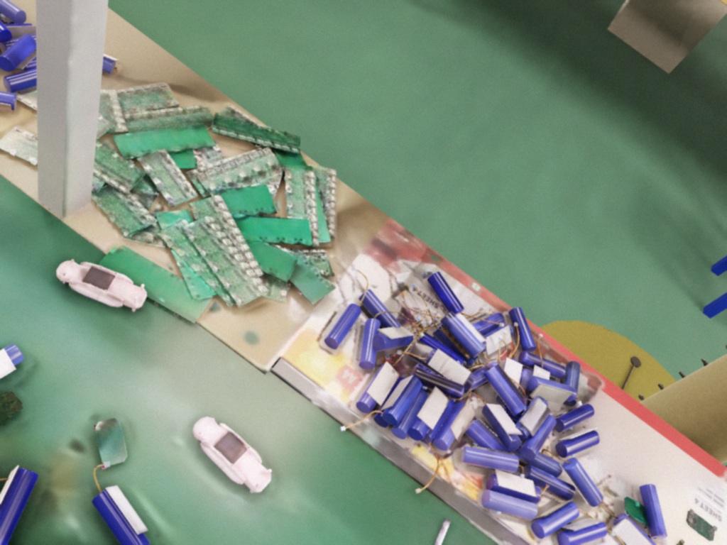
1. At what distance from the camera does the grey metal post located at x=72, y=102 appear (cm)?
61 centimetres
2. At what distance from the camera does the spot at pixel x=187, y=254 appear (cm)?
77 centimetres
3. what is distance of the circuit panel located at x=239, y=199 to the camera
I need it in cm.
85 centimetres
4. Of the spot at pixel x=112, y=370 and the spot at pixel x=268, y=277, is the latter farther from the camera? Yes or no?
yes
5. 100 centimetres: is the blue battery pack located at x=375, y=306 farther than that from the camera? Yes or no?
no
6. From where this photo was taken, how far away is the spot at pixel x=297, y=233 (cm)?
84 centimetres
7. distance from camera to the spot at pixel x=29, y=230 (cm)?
72 centimetres
